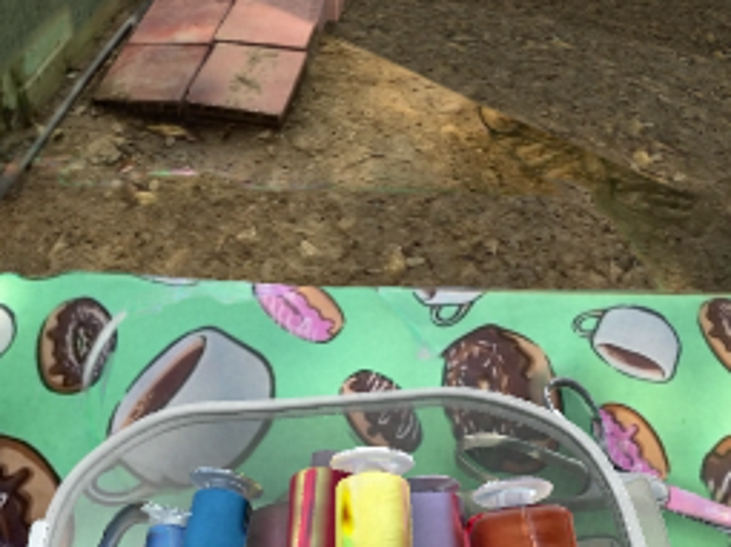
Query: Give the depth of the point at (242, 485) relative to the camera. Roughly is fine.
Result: 18cm
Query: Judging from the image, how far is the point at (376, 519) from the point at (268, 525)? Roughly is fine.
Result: 5cm
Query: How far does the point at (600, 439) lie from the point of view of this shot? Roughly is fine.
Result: 23cm
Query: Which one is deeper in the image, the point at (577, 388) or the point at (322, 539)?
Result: the point at (577, 388)
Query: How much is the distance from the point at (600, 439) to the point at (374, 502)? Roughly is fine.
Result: 11cm
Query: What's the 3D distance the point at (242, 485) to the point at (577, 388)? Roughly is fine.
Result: 14cm
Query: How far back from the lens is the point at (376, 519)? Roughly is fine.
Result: 16cm
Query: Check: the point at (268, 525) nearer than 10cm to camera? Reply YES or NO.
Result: NO
